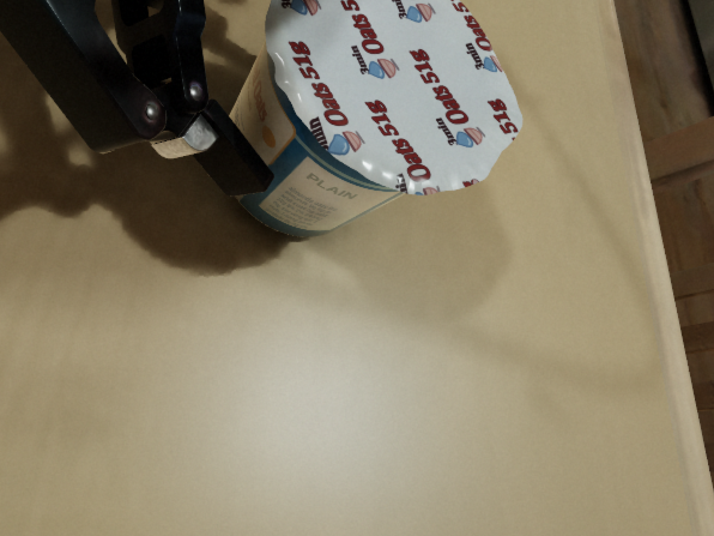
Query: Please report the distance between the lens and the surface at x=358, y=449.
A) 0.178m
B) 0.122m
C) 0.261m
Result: C
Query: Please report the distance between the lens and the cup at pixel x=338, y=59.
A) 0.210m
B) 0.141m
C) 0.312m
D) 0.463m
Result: A
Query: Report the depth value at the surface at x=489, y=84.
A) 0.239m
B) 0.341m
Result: A
